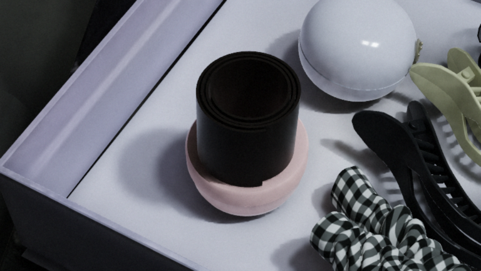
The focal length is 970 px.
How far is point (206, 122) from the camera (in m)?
0.363
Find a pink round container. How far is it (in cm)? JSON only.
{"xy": [214, 193], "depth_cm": 38.9}
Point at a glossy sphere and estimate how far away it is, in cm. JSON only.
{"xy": [364, 48], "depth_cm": 41.0}
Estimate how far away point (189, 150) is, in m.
0.396
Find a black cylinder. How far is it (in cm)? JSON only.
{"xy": [260, 139], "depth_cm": 35.8}
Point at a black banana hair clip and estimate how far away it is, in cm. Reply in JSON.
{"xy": [415, 150], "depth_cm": 39.0}
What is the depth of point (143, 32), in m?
0.420
